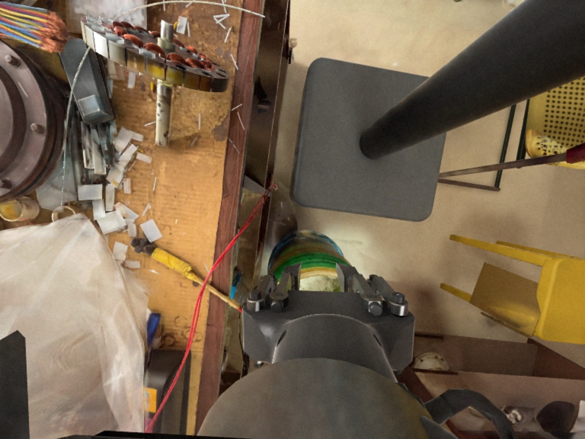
Q1. The white offcut at pixel <151, 232>: lateral and vertical shift needed to align the TCP? Report lengths in metres. Positive means left and down.
A1. [0.23, -0.02]

Q2. Give the sideways, vertical and forward/back distances from the fingertips to the dark grey block at pixel <84, 88>. Report lengths in metres. Use signs: + is left and down and forward.
A2. [0.29, -0.21, 0.03]

Q3. Let me know the depth of the white offcut at pixel <151, 232>. Report lengths in metres.
A3. 0.31

Q4. Is the surface at <135, 114> positioned less than 0.43 m from the arm's fingertips?
A4. Yes.

